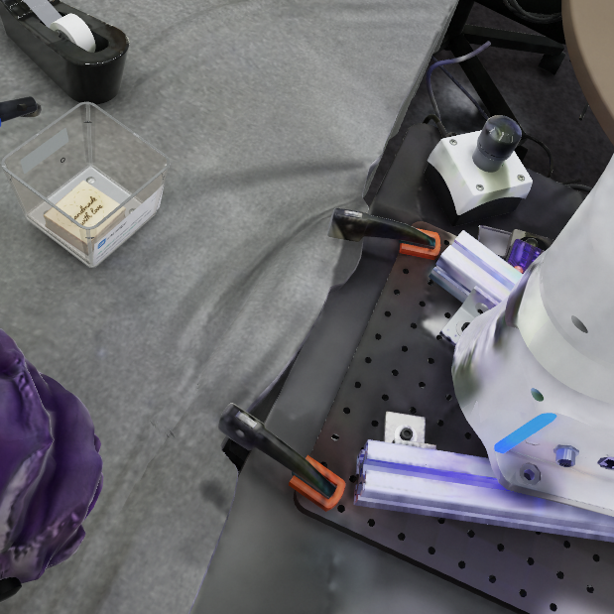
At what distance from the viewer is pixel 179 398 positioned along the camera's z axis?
687mm

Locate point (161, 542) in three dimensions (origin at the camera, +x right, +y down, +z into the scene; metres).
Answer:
(-0.105, 0.169, 0.624)

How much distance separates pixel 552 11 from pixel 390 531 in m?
1.130

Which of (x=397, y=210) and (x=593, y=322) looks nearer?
(x=593, y=322)

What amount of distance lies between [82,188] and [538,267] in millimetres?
407

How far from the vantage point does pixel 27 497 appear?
0.465 m

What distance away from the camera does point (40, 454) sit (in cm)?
45.2

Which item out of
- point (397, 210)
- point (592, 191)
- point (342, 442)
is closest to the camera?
point (592, 191)

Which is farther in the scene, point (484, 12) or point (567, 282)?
point (484, 12)

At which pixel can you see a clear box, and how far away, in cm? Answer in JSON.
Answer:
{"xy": [72, 137], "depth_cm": 73.3}

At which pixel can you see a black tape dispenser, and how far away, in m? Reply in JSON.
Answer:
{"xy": [14, 7], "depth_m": 0.799}

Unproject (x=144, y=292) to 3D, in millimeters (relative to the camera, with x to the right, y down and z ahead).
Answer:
(-141, -14, 730)

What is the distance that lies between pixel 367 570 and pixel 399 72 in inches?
21.27

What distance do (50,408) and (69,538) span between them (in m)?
0.077

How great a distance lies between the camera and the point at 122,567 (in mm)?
606

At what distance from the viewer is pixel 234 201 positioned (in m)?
0.792

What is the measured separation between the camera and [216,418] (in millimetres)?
671

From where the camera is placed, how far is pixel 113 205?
28.93 inches

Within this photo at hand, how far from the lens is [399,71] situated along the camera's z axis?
91.7 cm
